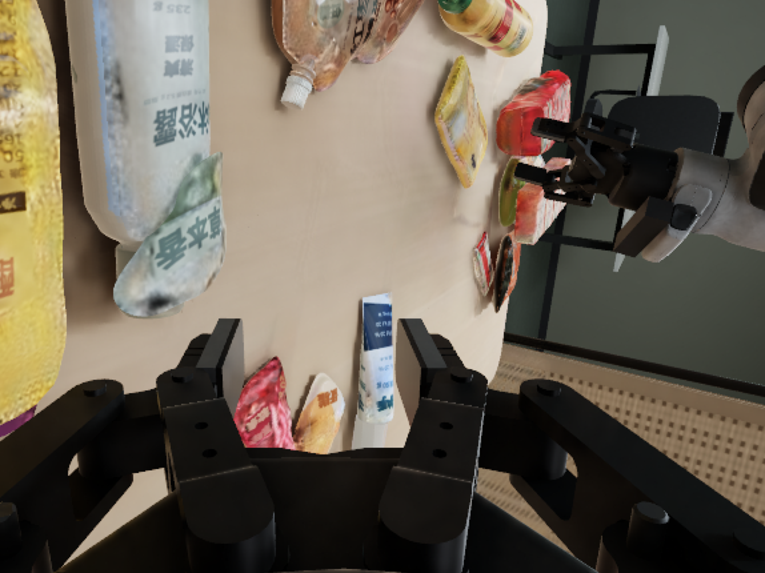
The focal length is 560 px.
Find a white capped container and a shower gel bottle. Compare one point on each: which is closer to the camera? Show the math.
White capped container: at (373, 327), depth ≈ 57.1 cm
Shower gel bottle: at (131, 147), depth ≈ 25.0 cm
Comparison: 25.0 < 57.1
Closer: shower gel bottle
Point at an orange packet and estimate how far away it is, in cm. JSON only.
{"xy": [325, 412], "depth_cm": 50.2}
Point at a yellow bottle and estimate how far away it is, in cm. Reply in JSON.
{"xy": [492, 7], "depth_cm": 56.6}
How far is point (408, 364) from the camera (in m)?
0.156
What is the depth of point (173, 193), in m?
0.271
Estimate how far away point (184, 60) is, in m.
0.261
